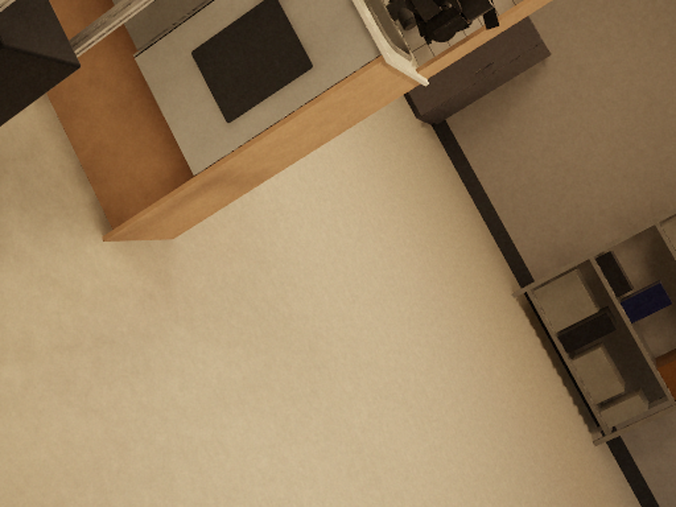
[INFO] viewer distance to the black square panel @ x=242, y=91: 167 cm
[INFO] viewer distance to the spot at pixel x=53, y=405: 141 cm
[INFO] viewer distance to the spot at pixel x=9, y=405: 133 cm
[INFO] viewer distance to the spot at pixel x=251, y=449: 187 cm
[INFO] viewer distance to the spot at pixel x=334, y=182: 338 cm
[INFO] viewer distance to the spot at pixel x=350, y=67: 160 cm
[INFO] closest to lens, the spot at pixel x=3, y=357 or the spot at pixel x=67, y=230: the spot at pixel x=3, y=357
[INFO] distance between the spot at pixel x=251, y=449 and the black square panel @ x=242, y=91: 74 cm
